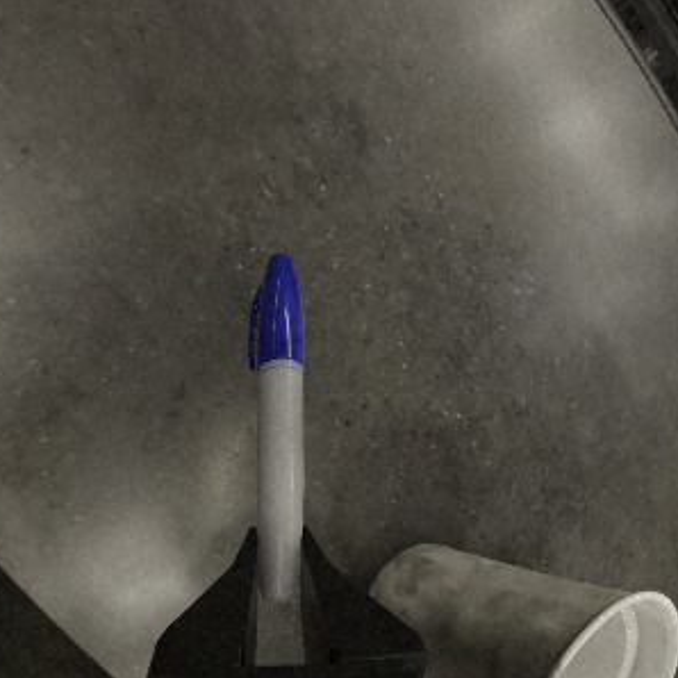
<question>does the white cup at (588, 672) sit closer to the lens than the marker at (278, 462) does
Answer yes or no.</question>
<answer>No.</answer>
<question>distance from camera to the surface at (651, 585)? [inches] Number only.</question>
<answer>17.3</answer>
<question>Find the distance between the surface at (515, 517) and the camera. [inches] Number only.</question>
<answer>14.6</answer>
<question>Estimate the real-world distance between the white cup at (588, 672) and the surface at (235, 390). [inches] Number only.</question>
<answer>8.7</answer>
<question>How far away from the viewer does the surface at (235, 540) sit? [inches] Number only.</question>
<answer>11.6</answer>
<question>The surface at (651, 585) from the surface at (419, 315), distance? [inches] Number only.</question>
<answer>12.6</answer>
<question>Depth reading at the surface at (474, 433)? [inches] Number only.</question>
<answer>14.1</answer>
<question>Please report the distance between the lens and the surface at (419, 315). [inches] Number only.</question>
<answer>13.4</answer>
